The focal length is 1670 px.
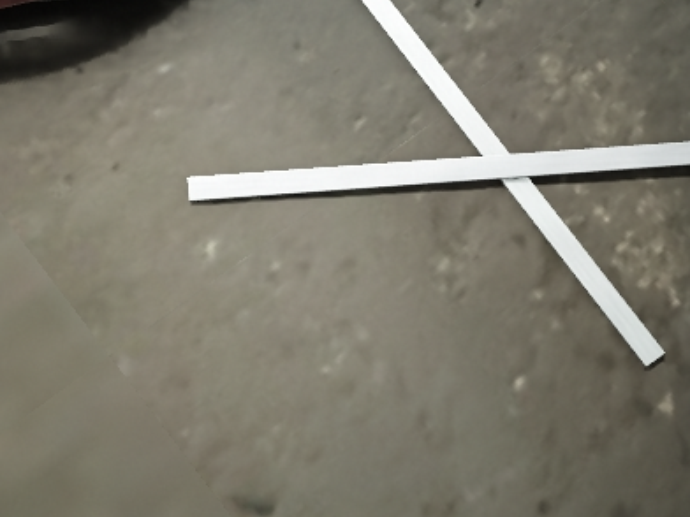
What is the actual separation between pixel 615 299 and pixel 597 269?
0.065ft

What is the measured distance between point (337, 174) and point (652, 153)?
0.187 meters

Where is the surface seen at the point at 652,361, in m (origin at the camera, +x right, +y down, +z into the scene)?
(0.174, 0.058, 0.957)

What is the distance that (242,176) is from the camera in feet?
3.163

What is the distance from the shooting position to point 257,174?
38.00 inches

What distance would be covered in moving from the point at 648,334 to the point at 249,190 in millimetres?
243

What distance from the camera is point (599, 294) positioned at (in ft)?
3.167

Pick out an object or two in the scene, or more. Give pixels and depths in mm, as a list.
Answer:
- straight strip (379, 180): 971 mm

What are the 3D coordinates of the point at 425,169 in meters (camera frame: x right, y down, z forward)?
(0.047, -0.052, 0.975)

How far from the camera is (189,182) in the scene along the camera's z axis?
37.81 inches

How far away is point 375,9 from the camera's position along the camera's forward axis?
3.291ft

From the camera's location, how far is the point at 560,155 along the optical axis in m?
0.985

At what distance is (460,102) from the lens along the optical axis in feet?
3.251

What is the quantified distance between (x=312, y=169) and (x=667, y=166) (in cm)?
21.0

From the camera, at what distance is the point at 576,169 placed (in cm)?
98.3
